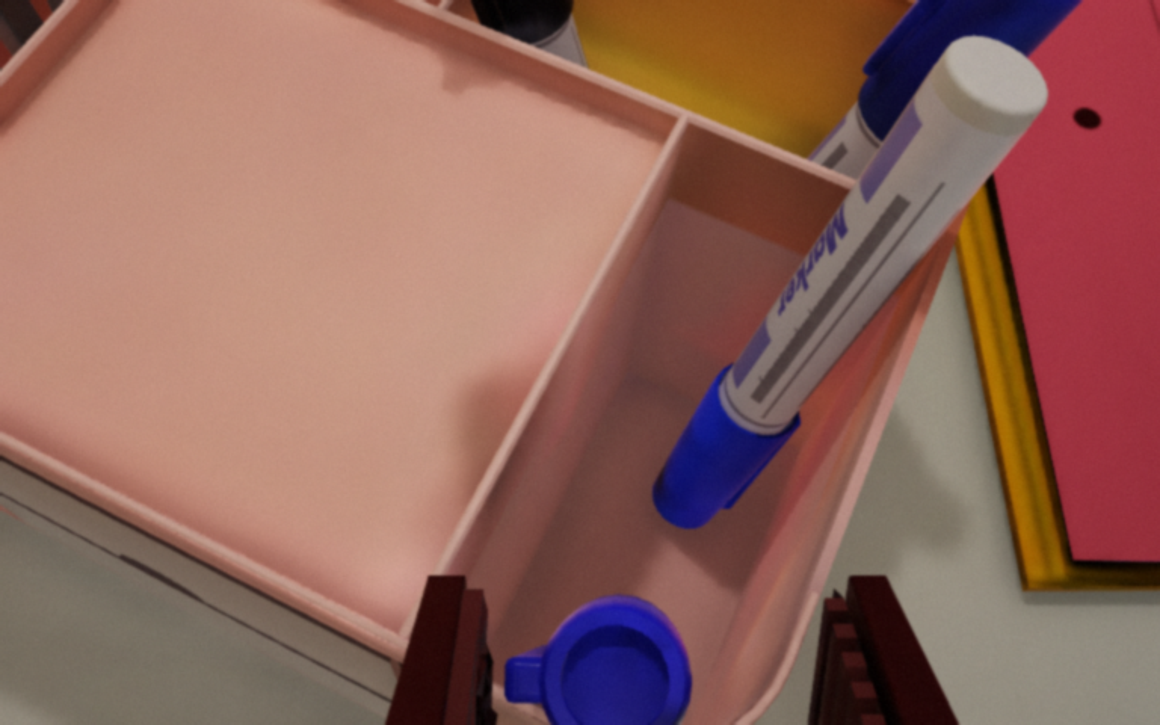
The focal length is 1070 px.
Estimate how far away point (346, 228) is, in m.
0.171
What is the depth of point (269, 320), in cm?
16.3
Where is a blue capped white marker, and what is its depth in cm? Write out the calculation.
Location: (919, 195)
Opposite edges: (838, 208), (915, 265)
Apparent size = sqrt((915 - 838)^2 + (265 - 208)^2) = 96 px
Physical size: about 1.4 cm
Distance = focal length * physical size / apparent size = 1070 * 1.4 / 96 = 15.6 cm
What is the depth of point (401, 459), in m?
0.155
